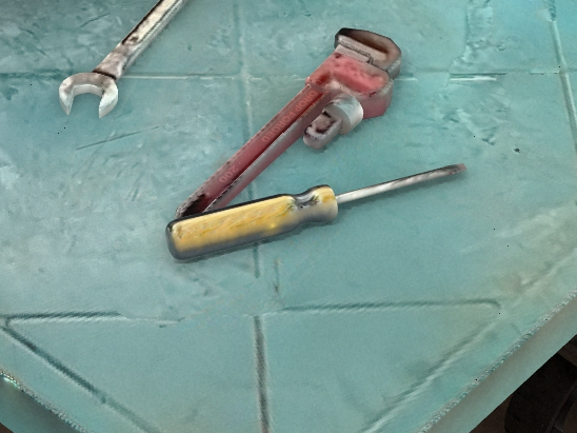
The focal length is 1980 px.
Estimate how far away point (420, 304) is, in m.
1.007
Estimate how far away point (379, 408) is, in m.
0.957
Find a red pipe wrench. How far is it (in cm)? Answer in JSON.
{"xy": [332, 92], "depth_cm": 109.4}
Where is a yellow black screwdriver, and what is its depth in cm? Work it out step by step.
Location: (271, 217)
Opposite edges: (312, 187), (321, 223)
Size in the image = √((321 − 312)² + (223 − 187)²) = 37 px
Physical size ≈ 1.9 cm
Depth = focal length × physical size / size in the image = 1980 × 1.9 / 37 = 101.7 cm
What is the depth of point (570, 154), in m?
1.094
